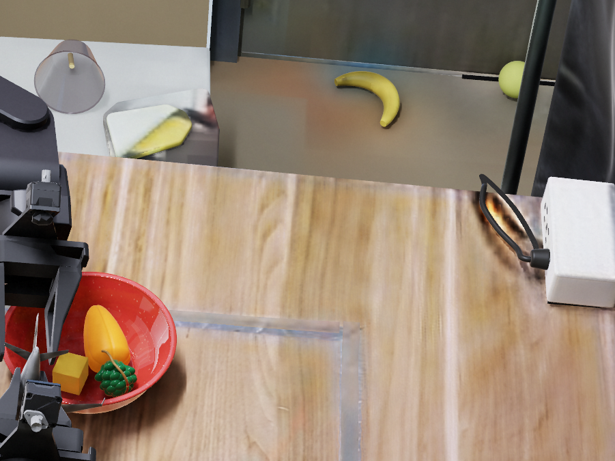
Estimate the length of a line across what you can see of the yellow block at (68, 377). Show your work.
True size ≈ 3.7 cm
Edge pixels: (65, 391), (75, 354)
Size in the image = √((75 - 65)² + (391 - 354)²) = 38 px
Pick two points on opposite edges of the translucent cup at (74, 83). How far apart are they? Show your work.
True size ≈ 10.8 cm
Edge pixels: (47, 56), (96, 104)
Size in the image = √((96 - 47)² + (104 - 56)²) = 69 px
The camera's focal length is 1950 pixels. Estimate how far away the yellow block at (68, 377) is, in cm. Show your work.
Distance = focal length × true size / size in the image = 1950 × 3.7 / 38 = 189.9 cm
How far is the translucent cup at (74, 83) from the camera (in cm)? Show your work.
Distance = focal length × true size / size in the image = 1950 × 10.8 / 69 = 305.2 cm
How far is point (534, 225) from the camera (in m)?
2.054
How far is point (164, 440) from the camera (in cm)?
182.2
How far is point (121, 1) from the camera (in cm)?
328.2
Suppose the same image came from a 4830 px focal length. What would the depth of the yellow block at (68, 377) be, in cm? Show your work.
Distance = focal length × true size / size in the image = 4830 × 3.7 / 38 = 470.3 cm
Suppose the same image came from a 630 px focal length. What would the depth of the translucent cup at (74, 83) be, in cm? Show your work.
Distance = focal length × true size / size in the image = 630 × 10.8 / 69 = 98.6 cm
